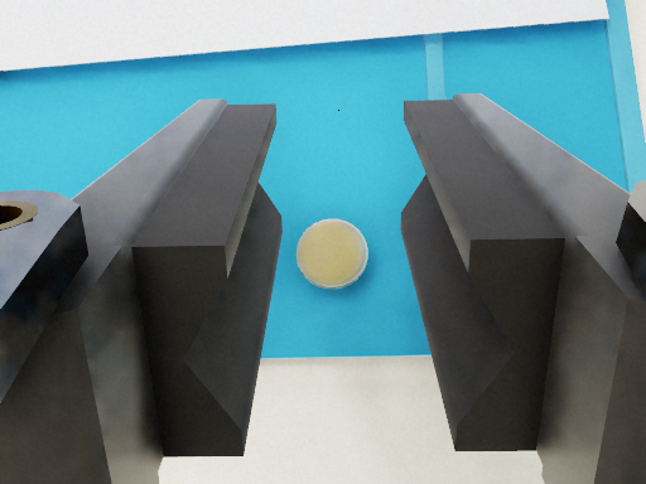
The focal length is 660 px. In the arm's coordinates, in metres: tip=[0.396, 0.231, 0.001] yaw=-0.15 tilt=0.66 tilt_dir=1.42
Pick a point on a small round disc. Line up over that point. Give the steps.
Small round disc: pixel (321, 262)
Going straight down, the gripper lands at: (340, 223)
Error right in the picture ≈ -0.004 m
Error up in the picture ≈ -0.009 m
Picture right, in the arm's axes = (cos(yaw), sin(yaw)) = (cos(-0.15), sin(-0.15)) = (0.989, -0.149)
Picture up, in the arm's axes = (-sin(yaw), cos(yaw)) = (0.149, 0.989)
Move = error right * picture right + error up * picture up = -0.004 * (0.989, -0.149) + (-0.009) * (0.149, 0.989) = (-0.005, -0.008) m
Target = tip + move = (0.396, 0.231) + (-0.005, -0.008) = (0.391, 0.223) m
Length of the move = sqrt((-0.005)^2 + (-0.008)^2) = 0.009 m
Lined up before moving (within 0.02 m)? 0.009 < 0.02, so yes
